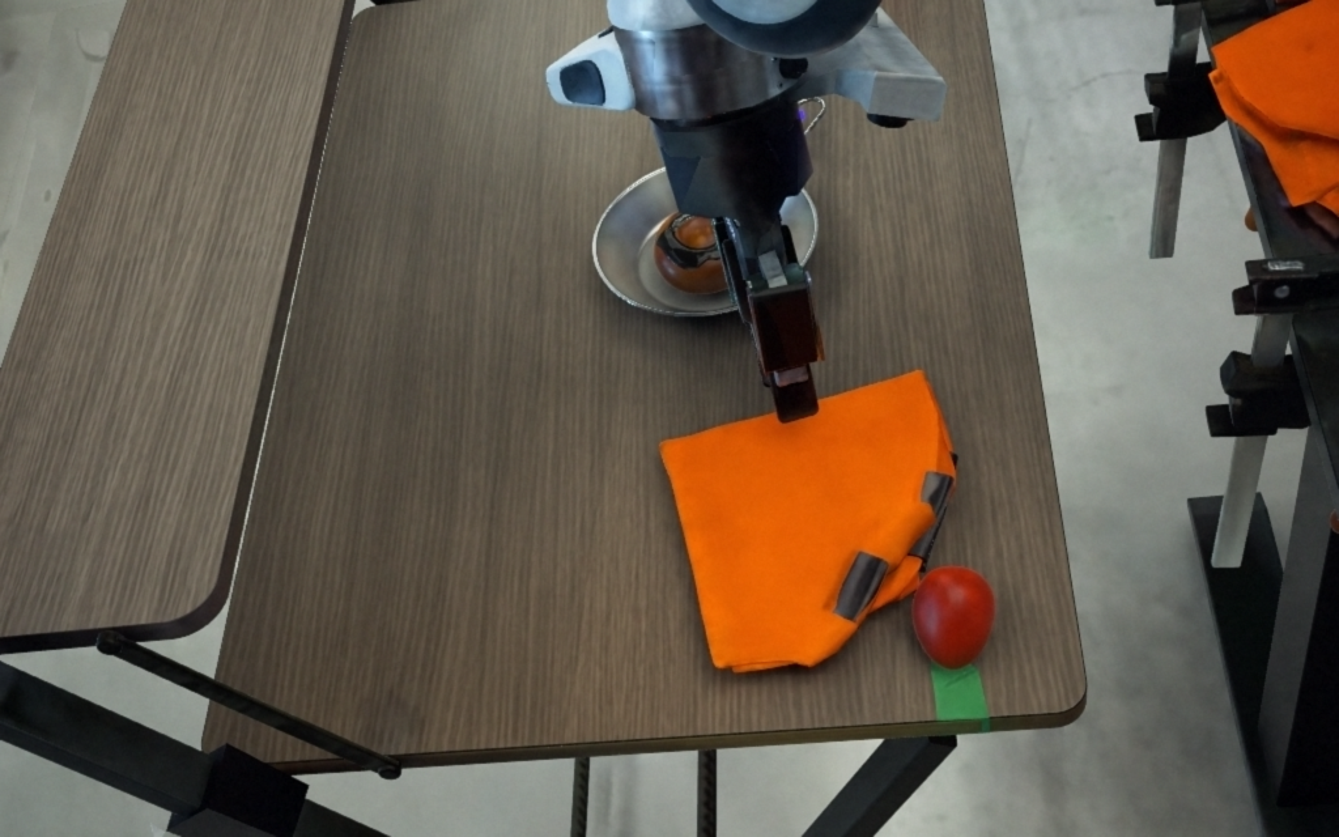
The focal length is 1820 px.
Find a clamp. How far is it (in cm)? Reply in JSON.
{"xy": [1187, 93], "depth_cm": 115.7}
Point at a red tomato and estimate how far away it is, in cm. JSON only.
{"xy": [961, 602], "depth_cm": 88.3}
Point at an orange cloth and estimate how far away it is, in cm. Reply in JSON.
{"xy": [815, 552], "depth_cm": 93.9}
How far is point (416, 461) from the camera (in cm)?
104.6
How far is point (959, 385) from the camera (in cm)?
102.0
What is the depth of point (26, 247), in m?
2.326
